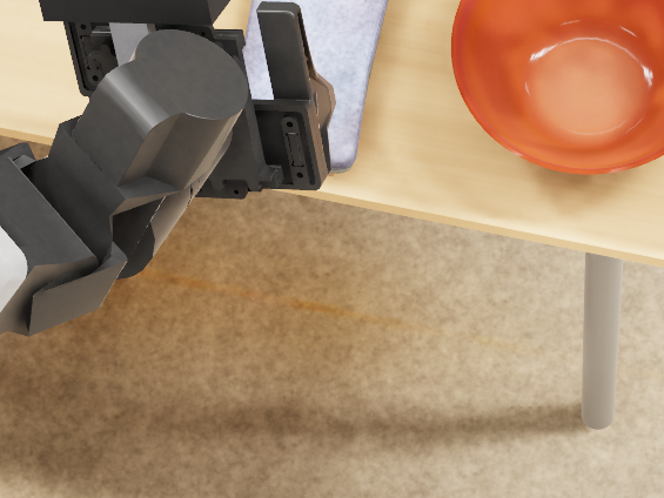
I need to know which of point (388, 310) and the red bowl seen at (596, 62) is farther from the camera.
point (388, 310)
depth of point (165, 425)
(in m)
2.11
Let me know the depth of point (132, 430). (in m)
2.11
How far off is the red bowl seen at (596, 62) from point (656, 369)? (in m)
0.46
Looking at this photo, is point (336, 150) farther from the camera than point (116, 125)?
yes
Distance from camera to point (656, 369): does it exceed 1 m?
yes
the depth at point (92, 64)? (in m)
1.58
